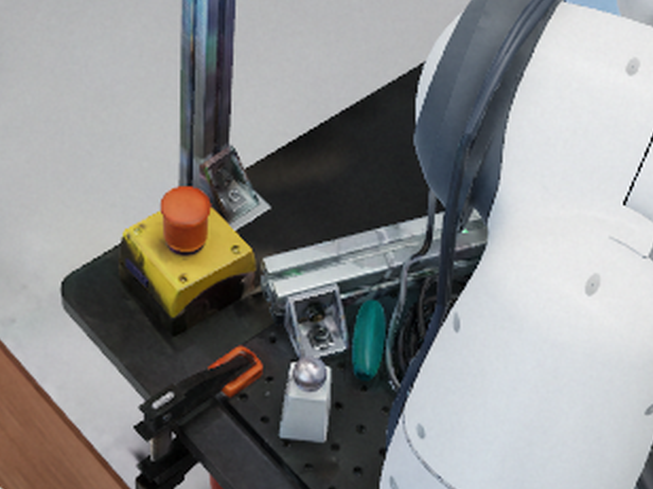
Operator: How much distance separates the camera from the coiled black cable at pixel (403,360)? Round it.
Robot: 1.3 meters
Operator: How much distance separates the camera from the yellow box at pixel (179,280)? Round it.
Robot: 1.3 meters
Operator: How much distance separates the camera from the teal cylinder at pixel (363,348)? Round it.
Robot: 1.3 meters
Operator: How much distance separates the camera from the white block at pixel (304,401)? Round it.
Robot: 1.3 meters
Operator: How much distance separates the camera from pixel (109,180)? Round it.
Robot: 2.4 meters
